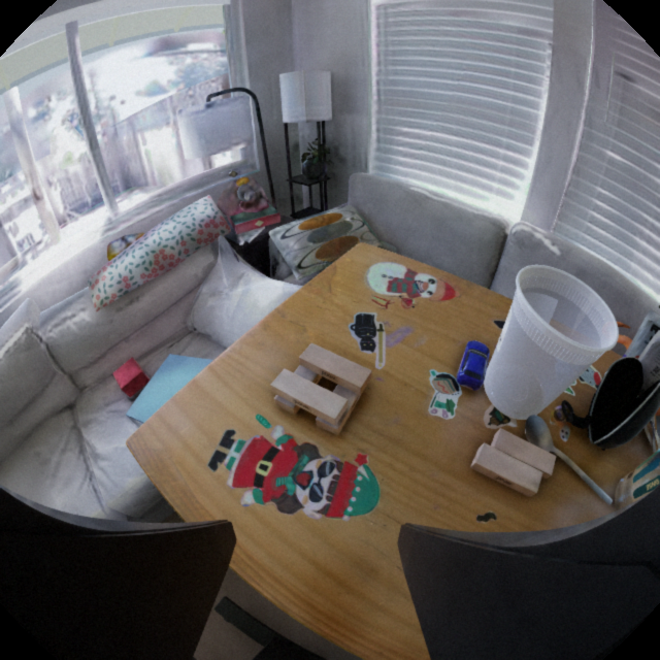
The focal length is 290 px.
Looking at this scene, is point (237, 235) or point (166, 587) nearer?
point (166, 587)

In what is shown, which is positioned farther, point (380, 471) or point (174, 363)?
point (174, 363)

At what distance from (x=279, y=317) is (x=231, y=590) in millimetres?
1091

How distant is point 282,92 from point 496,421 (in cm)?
190.3

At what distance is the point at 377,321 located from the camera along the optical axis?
0.390 meters

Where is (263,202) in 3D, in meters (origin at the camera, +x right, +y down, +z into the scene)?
(-0.369, -0.707, 1.505)

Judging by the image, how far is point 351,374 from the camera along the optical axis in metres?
0.294

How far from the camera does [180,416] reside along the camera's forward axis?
11.53 inches

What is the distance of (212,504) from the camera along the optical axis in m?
0.226

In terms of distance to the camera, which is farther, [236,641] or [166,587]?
[236,641]

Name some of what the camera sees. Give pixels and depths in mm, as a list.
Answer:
- patterned cushion (306,258): 1280 mm
- flowered pillow (186,236): 1125 mm
- translucent plastic cup (543,329): 191 mm
- wooden block (501,435): 249 mm
- arc lamp (227,125): 1002 mm
- blue toy car (475,366): 300 mm

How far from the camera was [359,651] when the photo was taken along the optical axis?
5.17 inches

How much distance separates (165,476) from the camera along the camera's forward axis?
0.792 feet

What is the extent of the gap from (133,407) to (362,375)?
90.6 cm

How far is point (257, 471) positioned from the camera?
25.2 cm

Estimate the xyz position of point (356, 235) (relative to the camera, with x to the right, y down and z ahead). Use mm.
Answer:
(126, -452, 1360)

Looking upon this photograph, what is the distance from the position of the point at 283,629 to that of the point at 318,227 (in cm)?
167.8

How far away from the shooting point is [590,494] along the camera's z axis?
19.4cm
